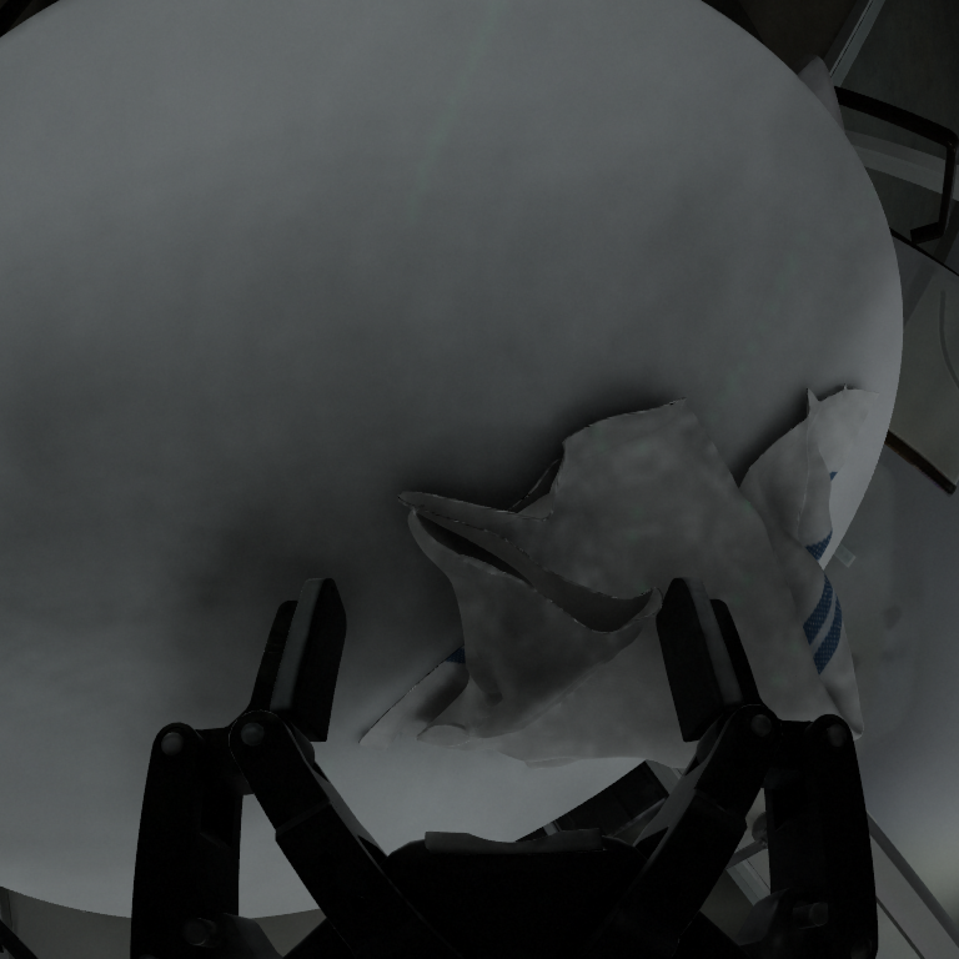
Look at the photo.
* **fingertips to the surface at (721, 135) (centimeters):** 13.9
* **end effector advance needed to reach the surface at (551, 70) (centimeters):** 3.3
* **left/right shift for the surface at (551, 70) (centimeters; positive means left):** -1.0
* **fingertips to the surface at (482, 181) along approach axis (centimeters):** 2.5
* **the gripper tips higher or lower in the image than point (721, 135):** lower
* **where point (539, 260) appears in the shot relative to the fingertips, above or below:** above
